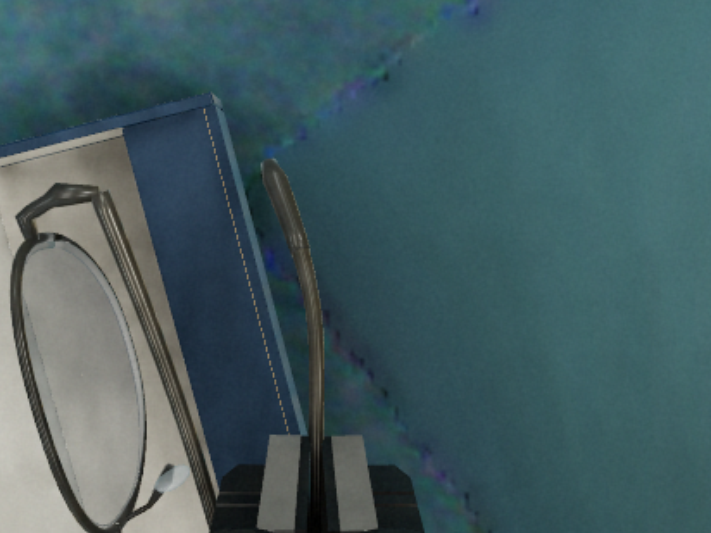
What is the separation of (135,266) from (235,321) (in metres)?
0.031

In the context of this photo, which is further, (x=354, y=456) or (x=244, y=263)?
(x=244, y=263)

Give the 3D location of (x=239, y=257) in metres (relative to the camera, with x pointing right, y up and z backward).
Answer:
(-0.021, 0.002, -0.206)

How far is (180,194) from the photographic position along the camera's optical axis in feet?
0.672

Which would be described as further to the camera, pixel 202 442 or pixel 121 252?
pixel 202 442

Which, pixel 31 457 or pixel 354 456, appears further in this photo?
pixel 31 457

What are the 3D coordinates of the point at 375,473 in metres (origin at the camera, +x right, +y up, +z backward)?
(0.003, -0.032, -0.176)

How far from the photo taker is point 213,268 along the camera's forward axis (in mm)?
206

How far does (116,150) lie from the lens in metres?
0.230

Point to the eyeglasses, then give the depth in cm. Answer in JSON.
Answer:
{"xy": [57, 340], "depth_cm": 18.8}

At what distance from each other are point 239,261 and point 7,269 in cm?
5.6

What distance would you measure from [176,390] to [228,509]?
0.029m

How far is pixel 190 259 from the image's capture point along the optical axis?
20.6 centimetres

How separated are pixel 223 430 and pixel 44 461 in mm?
49

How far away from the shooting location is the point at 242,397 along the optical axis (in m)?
0.209

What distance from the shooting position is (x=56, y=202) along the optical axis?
0.590ft

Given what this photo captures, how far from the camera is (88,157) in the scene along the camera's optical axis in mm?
230

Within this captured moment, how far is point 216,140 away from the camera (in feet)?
0.669
